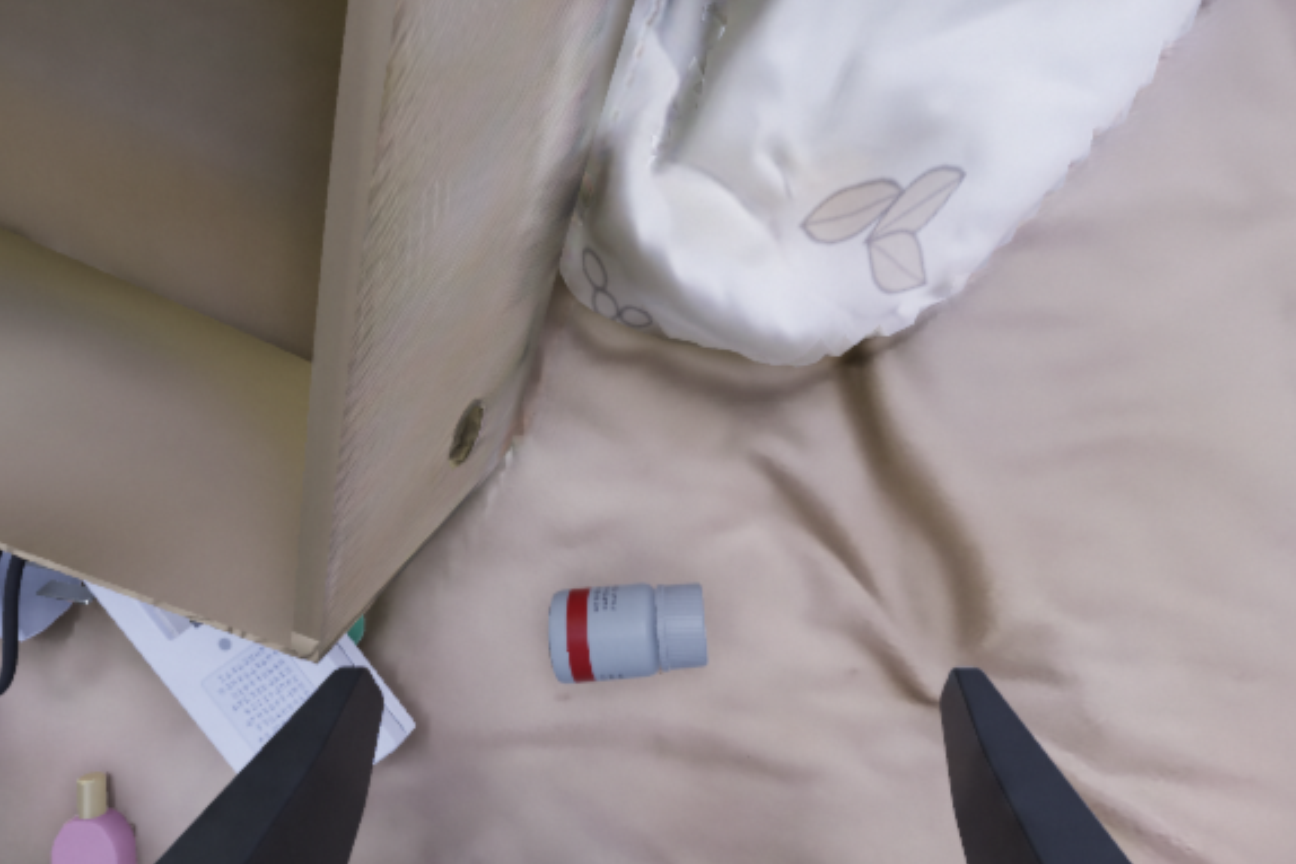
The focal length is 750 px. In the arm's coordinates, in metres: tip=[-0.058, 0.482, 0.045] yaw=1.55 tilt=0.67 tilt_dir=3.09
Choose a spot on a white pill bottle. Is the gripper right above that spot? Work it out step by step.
White pill bottle: at (601, 637)
Where the gripper would land: (679, 528)
Error right in the picture ≈ -0.022 m
Error up in the picture ≈ -0.028 m
Picture right, in the arm's axes = (cos(yaw), sin(yaw)) = (cos(1.55), sin(1.55)) = (0.021, 1.000)
Picture up, in the arm's axes = (-sin(yaw), cos(yaw)) = (-1.000, 0.021)
Move = error right · picture right + error up · picture up = -0.022 · (0.021, 1.000) + (-0.028) · (-1.000, 0.021) = (0.028, -0.023) m
Target = tip + move = (-0.058, 0.482) + (0.028, -0.023) = (-0.030, 0.459) m
Length of the move = √(0.028² + (-0.023)²) = 0.036 m
Lined up (within 0.02 m)? 0.036 ≥ 0.02, so no
